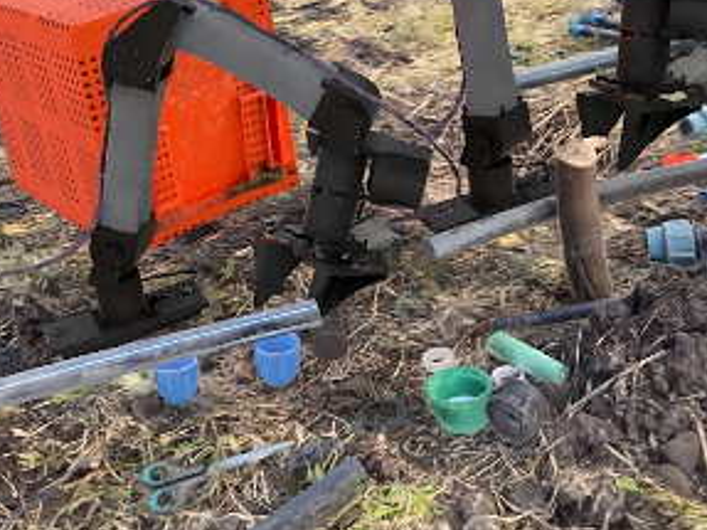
How much distance separates the camera from the spot at pixel (222, 163)? [m] Return JSON.
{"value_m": 1.74}
Assess if the spot at pixel (471, 186) is at a larger distance from the camera than the spot at pixel (331, 146). Return JSON.
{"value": true}
Is the spot at pixel (107, 363) farther from the camera than the spot at pixel (491, 205), or is it the other way around? Return JSON.
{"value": "spot at pixel (491, 205)"}
What depth does the camera see the scissors at (178, 486) at? [m] Return JSON.
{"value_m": 1.21}
Does the grey pipe at (114, 366) sit beyond the 0.8 m mark from the camera? Return JSON.
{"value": true}
I'd like to know the distance between the grey pipe at (114, 366) and the scissors at (178, 486). [m] Return JSON.
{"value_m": 0.14}
Estimate the distance from the camera to the spot at pixel (151, 343). [m] Return JSON.
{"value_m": 1.19}
What's the camera's distance to the spot at pixel (540, 395)? [m] Return JSON.
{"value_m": 1.23}
